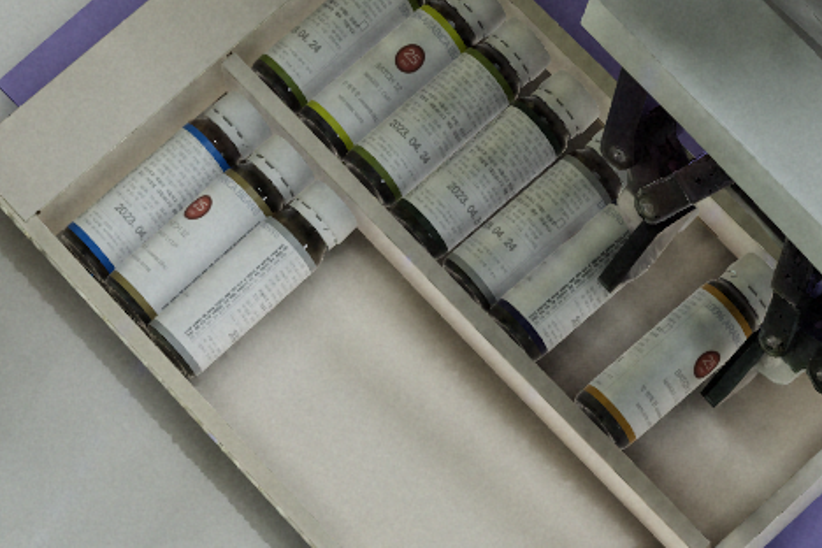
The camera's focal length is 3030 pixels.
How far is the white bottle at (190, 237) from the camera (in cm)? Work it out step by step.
Physical size ~ 2.1 cm
Opposite edges: (173, 217), (214, 263)
Size in the image = sqrt((214 - 173)**2 + (263 - 217)**2) = 62 px
Depth = focal length * physical size / size in the image = 3030 * 2.1 / 62 = 102.6 cm
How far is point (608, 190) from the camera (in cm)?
102.3
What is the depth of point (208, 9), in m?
1.055
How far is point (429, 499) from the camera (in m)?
1.008
